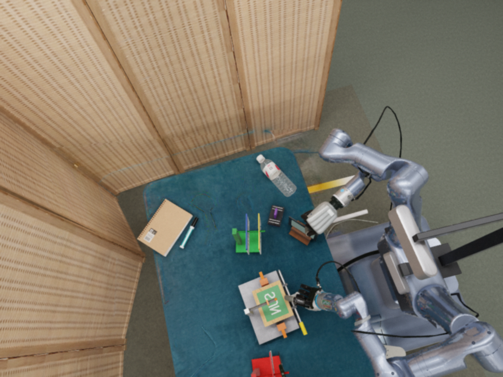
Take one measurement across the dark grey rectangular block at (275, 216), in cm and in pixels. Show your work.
Real size ~ 8.5 cm
Endpoints: (273, 225), (278, 206)
Size in the image = sqrt((278 - 273)**2 + (225 - 206)**2) = 20 px
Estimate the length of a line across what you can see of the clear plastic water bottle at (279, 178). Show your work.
Real size ~ 20.7 cm
Endpoints: (260, 159), (293, 193)
Size in the image = sqrt((293 - 260)**2 + (193 - 159)**2) = 47 px
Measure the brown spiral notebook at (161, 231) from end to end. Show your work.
Real size ~ 20.7 cm
Endpoints: (151, 247), (178, 206)
Size in the image = sqrt((178 - 151)**2 + (247 - 206)**2) = 49 px
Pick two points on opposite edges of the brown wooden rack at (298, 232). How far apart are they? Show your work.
Real size ~ 9.1 cm
Endpoints: (290, 230), (309, 241)
Size in the image = sqrt((309 - 290)**2 + (241 - 230)**2) = 22 px
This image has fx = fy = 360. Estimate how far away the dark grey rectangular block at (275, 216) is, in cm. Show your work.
Distance = focal length * real size / size in the image = 360 * 8.5 / 20 = 153.0 cm
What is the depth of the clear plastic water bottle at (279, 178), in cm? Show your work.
Distance = focal length * real size / size in the image = 360 * 20.7 / 47 = 158.6 cm
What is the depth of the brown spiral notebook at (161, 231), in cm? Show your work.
Distance = focal length * real size / size in the image = 360 * 20.7 / 49 = 152.1 cm
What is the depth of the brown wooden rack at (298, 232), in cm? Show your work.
Distance = focal length * real size / size in the image = 360 * 9.1 / 22 = 148.9 cm
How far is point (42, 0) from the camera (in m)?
1.141
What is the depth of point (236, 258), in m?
1.475
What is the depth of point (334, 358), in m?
1.315
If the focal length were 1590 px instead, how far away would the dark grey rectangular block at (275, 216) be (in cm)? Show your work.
Distance = focal length * real size / size in the image = 1590 * 8.5 / 20 = 675.8 cm
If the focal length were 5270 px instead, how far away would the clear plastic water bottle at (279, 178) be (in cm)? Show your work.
Distance = focal length * real size / size in the image = 5270 * 20.7 / 47 = 2321.0 cm
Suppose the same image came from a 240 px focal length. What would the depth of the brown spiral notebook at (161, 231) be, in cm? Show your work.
Distance = focal length * real size / size in the image = 240 * 20.7 / 49 = 101.4 cm
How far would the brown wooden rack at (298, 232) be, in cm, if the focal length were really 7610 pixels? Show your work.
Distance = focal length * real size / size in the image = 7610 * 9.1 / 22 = 3147.8 cm
